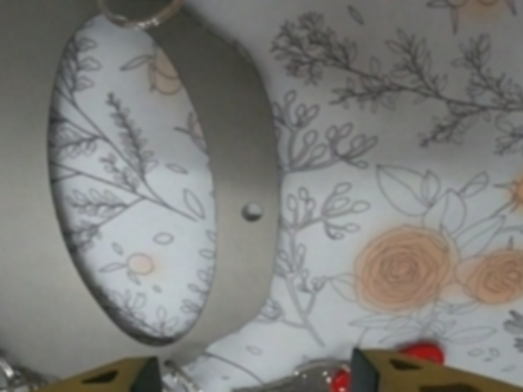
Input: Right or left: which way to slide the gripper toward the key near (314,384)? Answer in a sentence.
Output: I'd say right.
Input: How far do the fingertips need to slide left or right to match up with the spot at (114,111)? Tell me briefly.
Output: About 41 mm to the left.
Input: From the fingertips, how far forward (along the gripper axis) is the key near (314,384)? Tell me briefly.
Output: Approx. 56 mm.
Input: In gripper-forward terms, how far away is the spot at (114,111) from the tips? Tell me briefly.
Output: Looks like 53 mm.
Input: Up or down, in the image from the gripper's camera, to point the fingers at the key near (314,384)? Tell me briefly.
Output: Down, as the camera sees it.
